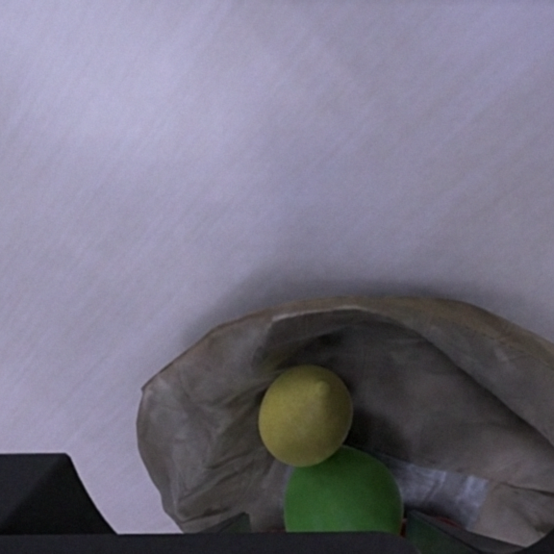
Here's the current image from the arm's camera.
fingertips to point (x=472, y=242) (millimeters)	110
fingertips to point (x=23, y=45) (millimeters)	197
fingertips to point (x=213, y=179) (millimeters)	128
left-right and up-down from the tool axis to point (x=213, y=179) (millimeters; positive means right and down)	-41, -115
